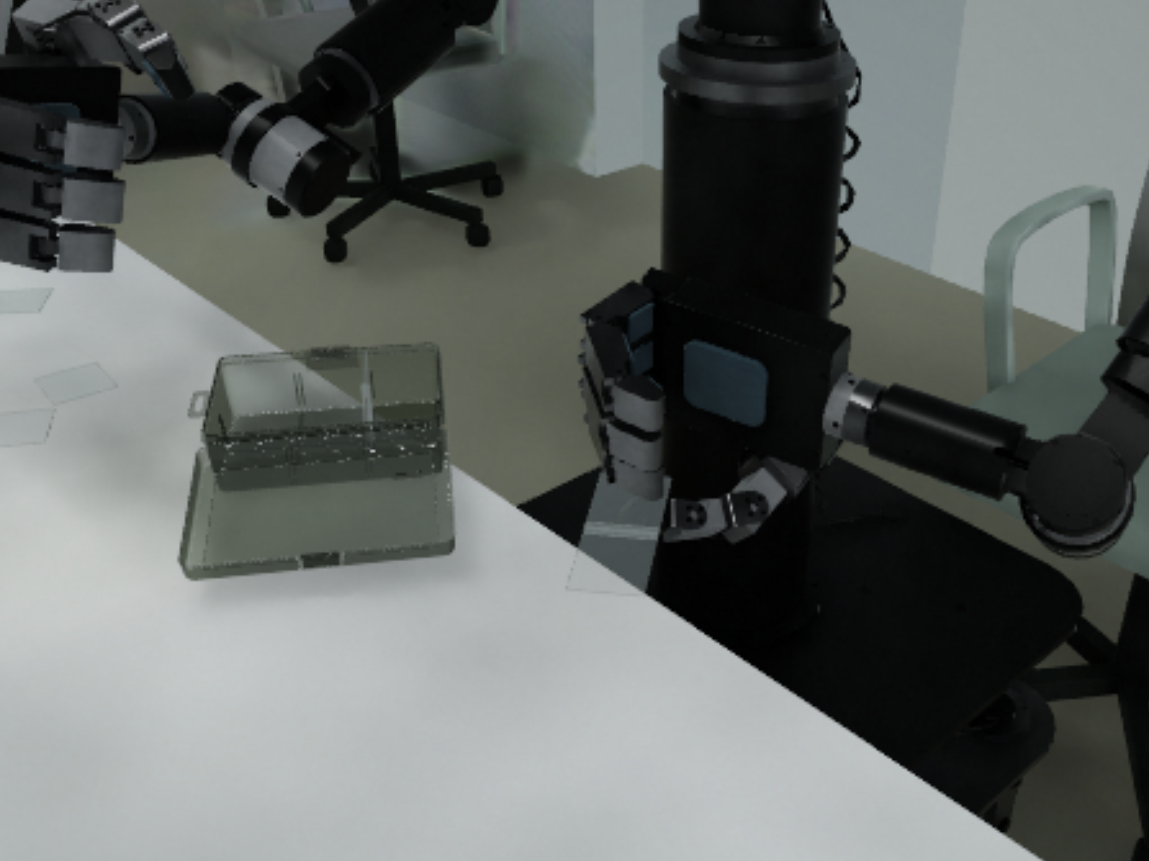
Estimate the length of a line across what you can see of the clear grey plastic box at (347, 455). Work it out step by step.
Physical size: about 16.8 cm
Edge pixels: (193, 469), (449, 446)
Apparent size = sqrt((449 - 193)^2 + (469 - 446)^2) = 257 px
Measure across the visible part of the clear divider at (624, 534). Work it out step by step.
Physical size: about 4.9 cm
Edge pixels: (583, 525), (656, 542)
Apparent size = sqrt((656 - 583)^2 + (542 - 525)^2) = 75 px
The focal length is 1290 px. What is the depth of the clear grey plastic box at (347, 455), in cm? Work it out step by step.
Distance from the camera = focal length * physical size / apparent size = 1290 * 16.8 / 257 = 84.3 cm
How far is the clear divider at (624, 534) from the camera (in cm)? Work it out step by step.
Distance from the camera = focal length * physical size / apparent size = 1290 * 4.9 / 75 = 84.3 cm
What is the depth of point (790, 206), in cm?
106.2
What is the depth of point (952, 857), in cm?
64.6
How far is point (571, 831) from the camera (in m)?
0.650
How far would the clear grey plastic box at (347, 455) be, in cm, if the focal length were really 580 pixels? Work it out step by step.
Distance from the camera = focal length * physical size / apparent size = 580 * 16.8 / 257 = 37.9 cm
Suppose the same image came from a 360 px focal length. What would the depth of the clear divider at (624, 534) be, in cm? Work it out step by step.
Distance from the camera = focal length * physical size / apparent size = 360 * 4.9 / 75 = 23.5 cm
